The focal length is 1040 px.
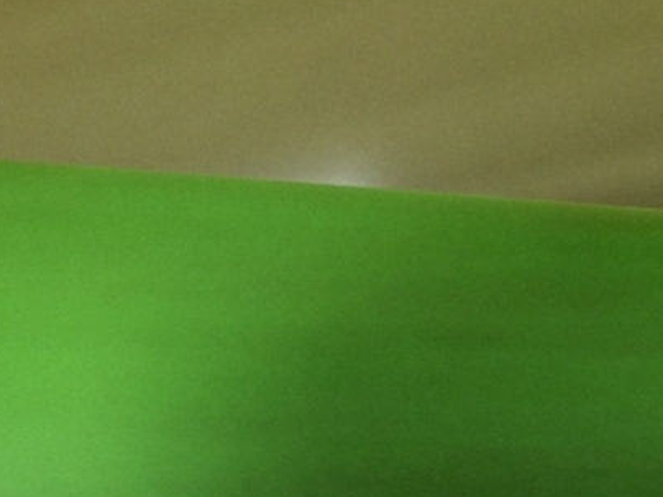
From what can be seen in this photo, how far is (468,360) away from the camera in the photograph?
7.4cm

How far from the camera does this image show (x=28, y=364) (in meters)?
0.07

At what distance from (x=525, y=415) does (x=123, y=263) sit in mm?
31

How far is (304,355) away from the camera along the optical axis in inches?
2.89

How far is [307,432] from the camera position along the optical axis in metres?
0.07

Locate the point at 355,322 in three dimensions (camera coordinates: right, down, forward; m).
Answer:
(0.002, 0.005, 0.075)

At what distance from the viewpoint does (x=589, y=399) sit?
0.07 m

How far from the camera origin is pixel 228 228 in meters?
0.08

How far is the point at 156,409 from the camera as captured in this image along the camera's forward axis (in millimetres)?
71

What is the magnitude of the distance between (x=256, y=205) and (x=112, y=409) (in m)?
0.02

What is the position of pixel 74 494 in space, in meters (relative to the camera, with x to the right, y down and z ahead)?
(-0.017, 0.016, 0.069)

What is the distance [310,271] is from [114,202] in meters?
0.02

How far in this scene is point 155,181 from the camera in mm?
87

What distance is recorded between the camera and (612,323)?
77 mm

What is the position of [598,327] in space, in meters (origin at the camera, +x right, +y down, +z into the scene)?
(0.019, 0.006, 0.077)
